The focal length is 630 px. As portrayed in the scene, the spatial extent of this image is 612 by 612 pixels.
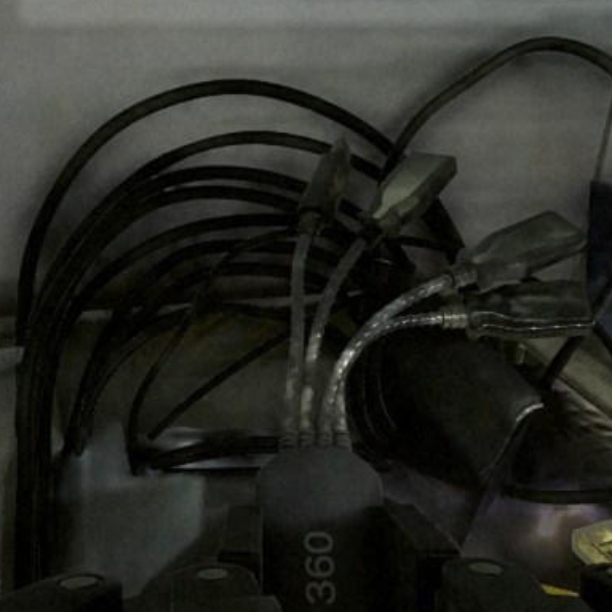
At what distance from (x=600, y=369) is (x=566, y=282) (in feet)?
0.137

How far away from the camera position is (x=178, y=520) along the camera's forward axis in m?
0.195

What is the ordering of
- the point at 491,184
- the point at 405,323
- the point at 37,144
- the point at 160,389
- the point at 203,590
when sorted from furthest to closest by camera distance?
the point at 491,184 > the point at 160,389 > the point at 37,144 > the point at 405,323 > the point at 203,590

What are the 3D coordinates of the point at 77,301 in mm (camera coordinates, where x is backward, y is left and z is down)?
(-200, 74, -1)

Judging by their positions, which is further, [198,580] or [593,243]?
[593,243]

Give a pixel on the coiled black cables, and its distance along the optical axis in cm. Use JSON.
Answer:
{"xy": [120, 210], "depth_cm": 20.4}

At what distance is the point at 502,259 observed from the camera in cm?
18.0

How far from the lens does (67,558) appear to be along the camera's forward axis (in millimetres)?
178

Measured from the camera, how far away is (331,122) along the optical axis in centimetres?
22.6

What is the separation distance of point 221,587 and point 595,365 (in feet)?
0.549

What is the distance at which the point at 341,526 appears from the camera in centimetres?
13.2

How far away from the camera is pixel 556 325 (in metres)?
0.181

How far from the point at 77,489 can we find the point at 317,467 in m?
0.091

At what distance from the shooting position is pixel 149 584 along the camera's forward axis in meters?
0.097

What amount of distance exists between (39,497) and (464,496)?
0.121m

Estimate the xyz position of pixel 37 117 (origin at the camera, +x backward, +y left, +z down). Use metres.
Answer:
(-0.200, 0.086, -0.060)

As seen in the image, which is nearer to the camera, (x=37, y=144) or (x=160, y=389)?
(x=37, y=144)

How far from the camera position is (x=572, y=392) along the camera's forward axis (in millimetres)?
201
